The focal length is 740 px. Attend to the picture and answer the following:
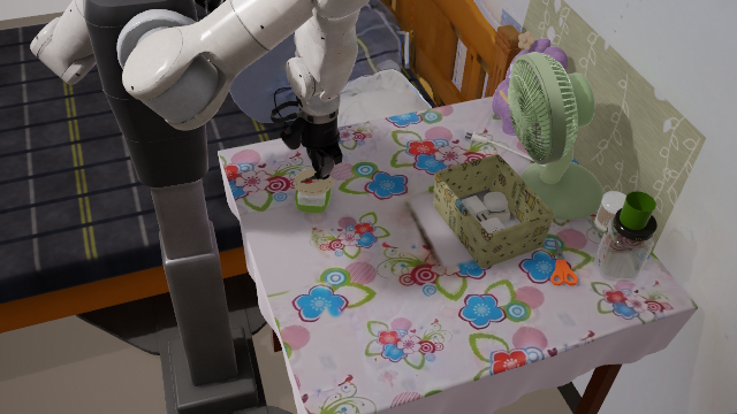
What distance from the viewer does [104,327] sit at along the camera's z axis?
2.148 m

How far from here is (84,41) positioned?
1446 mm

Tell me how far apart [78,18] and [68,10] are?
0.035 metres

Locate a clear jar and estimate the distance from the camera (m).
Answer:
(624,252), 1.404 m

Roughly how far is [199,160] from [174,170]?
0.050m

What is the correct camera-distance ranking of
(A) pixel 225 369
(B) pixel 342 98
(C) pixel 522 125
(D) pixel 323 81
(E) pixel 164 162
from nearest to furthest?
1. (D) pixel 323 81
2. (E) pixel 164 162
3. (C) pixel 522 125
4. (A) pixel 225 369
5. (B) pixel 342 98

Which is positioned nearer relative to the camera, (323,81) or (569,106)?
(323,81)

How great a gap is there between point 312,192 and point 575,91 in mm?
564

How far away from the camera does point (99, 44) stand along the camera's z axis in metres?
1.147

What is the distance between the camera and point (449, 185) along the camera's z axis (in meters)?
1.576

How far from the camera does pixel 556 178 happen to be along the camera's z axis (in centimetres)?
160.5

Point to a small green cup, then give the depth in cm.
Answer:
(635, 204), 140.0 cm

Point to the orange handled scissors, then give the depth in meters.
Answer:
(560,273), 1.473 meters

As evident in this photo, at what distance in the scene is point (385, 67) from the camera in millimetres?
2323

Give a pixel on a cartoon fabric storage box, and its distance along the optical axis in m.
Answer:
[479,177], 1.601 m

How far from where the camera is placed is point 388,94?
2.154 m

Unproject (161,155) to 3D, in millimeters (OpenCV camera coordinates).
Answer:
(-376, -93, 1346)

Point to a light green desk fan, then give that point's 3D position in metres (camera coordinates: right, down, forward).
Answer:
(557, 101), at (0.354, -0.197, 1.385)

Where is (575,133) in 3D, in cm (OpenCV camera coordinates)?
(40.0, -14.2, 143.4)

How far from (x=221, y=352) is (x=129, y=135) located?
0.740m

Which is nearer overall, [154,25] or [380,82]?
[154,25]

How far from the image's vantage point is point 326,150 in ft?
4.714
